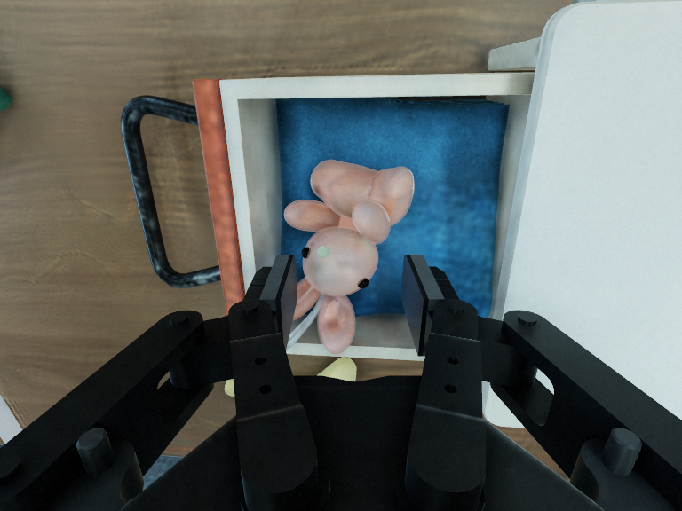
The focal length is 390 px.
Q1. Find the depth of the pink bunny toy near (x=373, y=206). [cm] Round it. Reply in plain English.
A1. The depth of the pink bunny toy near (x=373, y=206) is 15 cm.

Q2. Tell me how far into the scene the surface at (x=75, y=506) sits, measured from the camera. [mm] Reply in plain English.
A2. The camera sees the surface at (x=75, y=506) at a depth of 70 mm.

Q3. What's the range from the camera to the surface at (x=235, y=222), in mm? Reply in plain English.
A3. From the lens, the surface at (x=235, y=222) is about 153 mm away.

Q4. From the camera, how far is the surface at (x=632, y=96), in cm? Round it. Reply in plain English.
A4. In this image, the depth of the surface at (x=632, y=96) is roughly 11 cm.

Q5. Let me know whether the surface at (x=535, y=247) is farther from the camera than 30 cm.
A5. No

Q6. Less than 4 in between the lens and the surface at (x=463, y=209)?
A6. No

